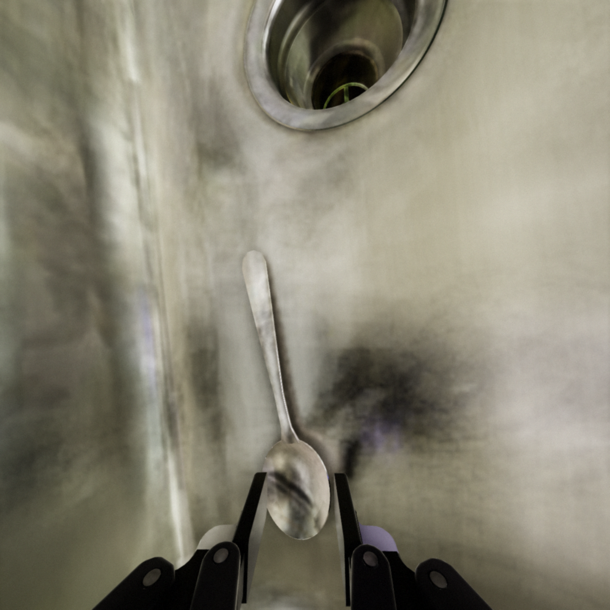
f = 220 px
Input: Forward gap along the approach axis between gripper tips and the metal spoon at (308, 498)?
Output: 0.8 centimetres
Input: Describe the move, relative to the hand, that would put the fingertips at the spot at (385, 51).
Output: right by 5.7 centimetres, up by 26.8 centimetres and forward by 1.6 centimetres
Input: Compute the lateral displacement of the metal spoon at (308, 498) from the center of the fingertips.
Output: right by 0.5 centimetres
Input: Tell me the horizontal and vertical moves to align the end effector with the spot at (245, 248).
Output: left by 3.4 centimetres and up by 13.4 centimetres
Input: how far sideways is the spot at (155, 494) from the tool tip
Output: left by 8.7 centimetres
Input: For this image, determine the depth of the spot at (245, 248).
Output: 13.9 centimetres
